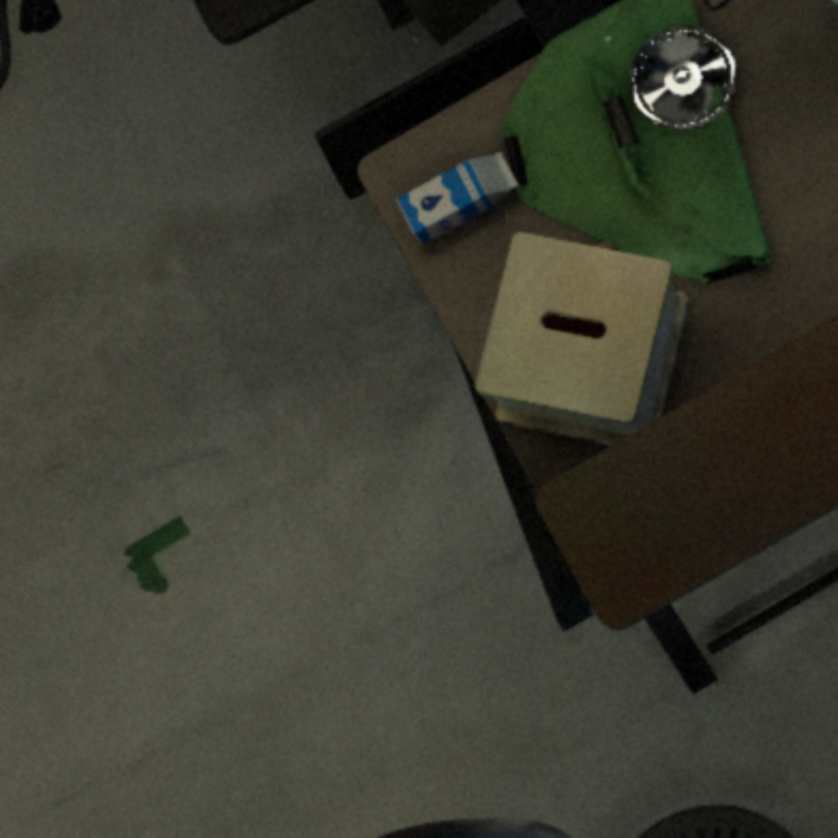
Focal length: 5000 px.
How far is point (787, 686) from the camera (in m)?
5.150
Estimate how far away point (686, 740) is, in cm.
515.9
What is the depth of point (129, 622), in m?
5.323
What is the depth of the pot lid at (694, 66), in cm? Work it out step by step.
Actual size ≈ 9.9 cm
Edge pixels: (645, 116), (721, 40)
Apparent size = √((721 − 645)² + (116 − 40)²) = 107 px
Depth = focal length × actual size / apparent size = 5000 × 9.9 / 107 = 462.6 cm
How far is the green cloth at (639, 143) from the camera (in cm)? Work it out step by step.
Actual size ≈ 20.5 cm
Edge pixels: (516, 182), (730, 115)
Apparent size = √((730 − 516)² + (182 − 115)²) = 224 px
Depth = focal length × actual size / apparent size = 5000 × 20.5 / 224 = 457.6 cm
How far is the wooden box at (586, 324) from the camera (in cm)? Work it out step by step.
Actual size ≈ 18.0 cm
Edge pixels: (559, 434), (607, 242)
Apparent size = √((607 − 559)² + (434 − 242)²) = 198 px
Depth = focal length × actual size / apparent size = 5000 × 18.0 / 198 = 454.5 cm
